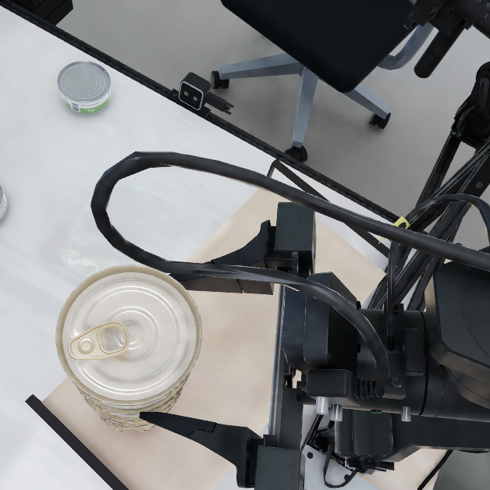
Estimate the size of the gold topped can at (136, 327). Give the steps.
Actual size ≈ 8.6 cm
Endpoints: (77, 386), (180, 284)
Size in pixels = √((180 - 77)² + (386 - 284)²) = 145 px
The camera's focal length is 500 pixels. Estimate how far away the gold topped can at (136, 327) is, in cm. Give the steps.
Distance = focal length · actual size / size in pixels = 500 · 8.6 / 145 = 29.7 cm
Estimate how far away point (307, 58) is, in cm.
140.5
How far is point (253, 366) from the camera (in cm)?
56.5
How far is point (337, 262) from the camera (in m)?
0.626
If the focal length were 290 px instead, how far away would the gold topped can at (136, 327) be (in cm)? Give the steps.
Distance = focal length · actual size / size in pixels = 290 · 8.6 / 145 = 17.2 cm
